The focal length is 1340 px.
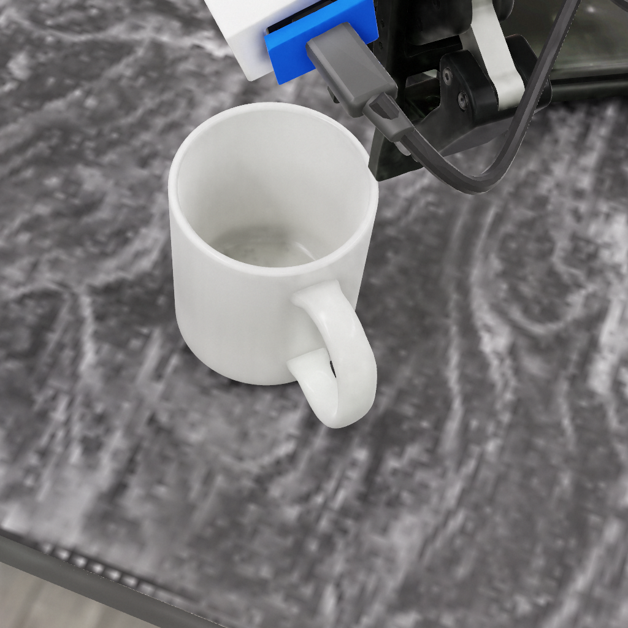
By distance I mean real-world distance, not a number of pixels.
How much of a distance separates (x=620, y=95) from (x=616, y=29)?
0.109 ft

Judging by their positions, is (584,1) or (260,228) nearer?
(260,228)

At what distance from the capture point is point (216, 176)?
0.561 metres

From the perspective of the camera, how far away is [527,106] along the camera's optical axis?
13.54 inches

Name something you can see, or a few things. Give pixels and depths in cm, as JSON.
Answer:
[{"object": "white mug", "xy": [237, 220], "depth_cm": 59.8}]

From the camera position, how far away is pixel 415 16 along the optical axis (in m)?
0.418

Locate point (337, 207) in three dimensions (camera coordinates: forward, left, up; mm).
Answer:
(570, -10, 45)

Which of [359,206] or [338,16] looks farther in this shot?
[359,206]

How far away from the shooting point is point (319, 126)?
53.8 centimetres

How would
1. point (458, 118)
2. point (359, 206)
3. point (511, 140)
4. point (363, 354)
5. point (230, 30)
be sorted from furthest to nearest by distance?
point (359, 206), point (363, 354), point (458, 118), point (511, 140), point (230, 30)

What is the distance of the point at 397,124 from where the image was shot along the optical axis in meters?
0.298

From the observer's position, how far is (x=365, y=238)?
514 mm

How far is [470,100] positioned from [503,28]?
0.898 ft

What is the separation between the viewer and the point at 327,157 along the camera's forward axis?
1.806 ft

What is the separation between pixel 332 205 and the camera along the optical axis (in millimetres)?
572

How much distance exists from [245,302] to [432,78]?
0.381 feet

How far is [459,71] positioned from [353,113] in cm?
10.6

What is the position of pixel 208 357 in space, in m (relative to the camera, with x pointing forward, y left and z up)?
(0.573, 0.045, -0.019)
